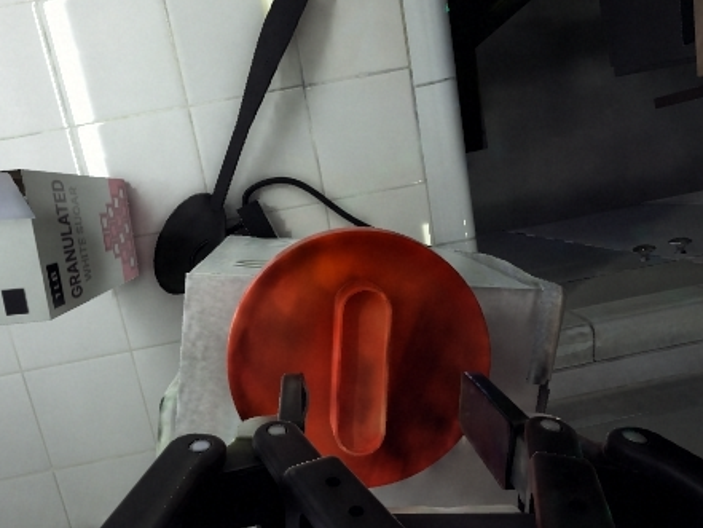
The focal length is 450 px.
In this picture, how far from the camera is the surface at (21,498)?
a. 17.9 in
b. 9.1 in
a
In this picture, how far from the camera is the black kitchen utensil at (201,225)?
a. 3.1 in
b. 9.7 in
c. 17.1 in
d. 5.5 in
c
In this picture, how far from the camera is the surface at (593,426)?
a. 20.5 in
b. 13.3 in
a
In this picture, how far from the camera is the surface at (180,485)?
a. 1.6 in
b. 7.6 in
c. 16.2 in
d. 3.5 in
d
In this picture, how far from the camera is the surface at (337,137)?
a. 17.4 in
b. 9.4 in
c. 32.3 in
a
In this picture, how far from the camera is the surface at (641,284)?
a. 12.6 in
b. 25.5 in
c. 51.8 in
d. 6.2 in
b
